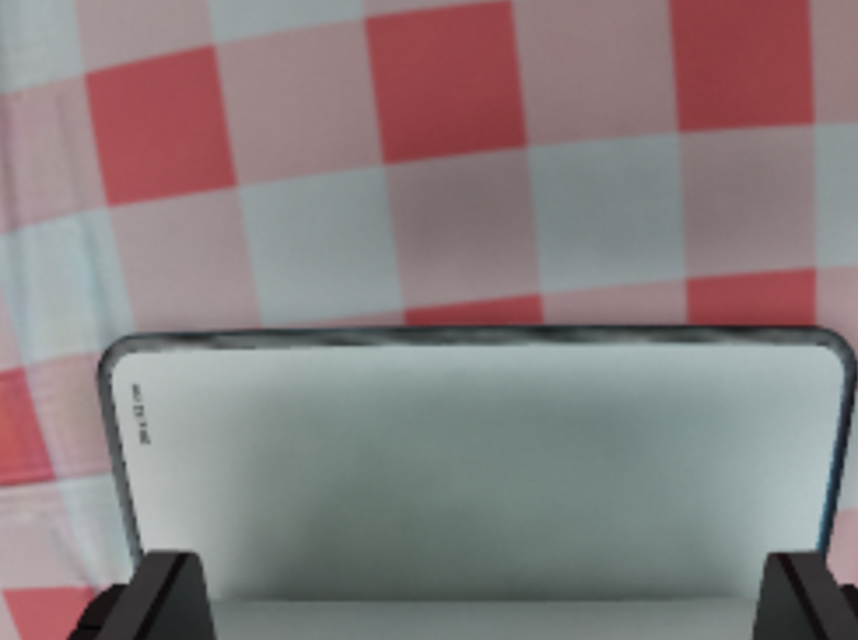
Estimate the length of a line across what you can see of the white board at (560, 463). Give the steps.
Real span ~ 22.9 cm
Edges: (112, 463), (843, 463)
Span in pixels = 843 - 112 = 731 px
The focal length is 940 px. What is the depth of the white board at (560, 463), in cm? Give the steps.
Distance = focal length * real span / span in pixels = 940 * 22.9 / 731 = 29.4 cm
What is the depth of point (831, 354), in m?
0.266
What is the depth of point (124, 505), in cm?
28.5
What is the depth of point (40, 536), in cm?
29.6
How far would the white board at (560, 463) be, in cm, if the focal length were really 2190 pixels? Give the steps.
Distance = focal length * real span / span in pixels = 2190 * 22.9 / 731 = 68.6 cm
